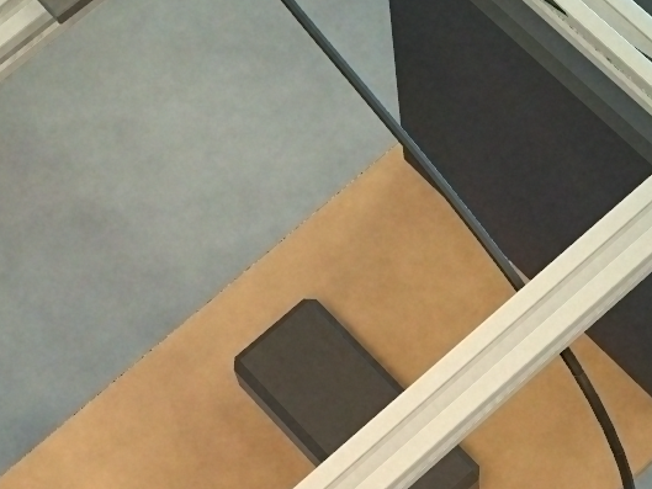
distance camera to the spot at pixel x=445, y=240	1.10 metres
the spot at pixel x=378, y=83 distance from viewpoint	1.34 metres
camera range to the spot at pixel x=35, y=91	1.36 metres
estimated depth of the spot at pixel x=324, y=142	1.32 metres
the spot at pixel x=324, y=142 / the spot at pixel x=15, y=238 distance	0.22 metres
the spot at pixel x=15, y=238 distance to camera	1.31 metres
